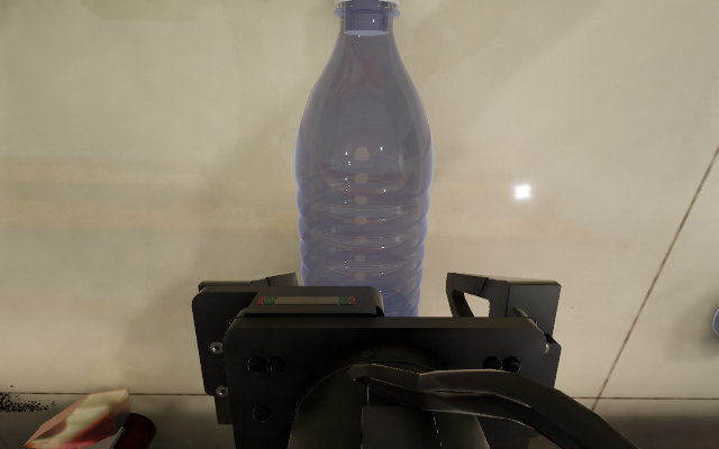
As far as I can tell, the spot at (35, 45) is 19.1 cm from the camera.
The spot at (534, 370) appears at a camera distance of 10.5 cm.
The straight-line distance between the spot at (383, 326) and the spot at (534, 370) is 5.1 cm.
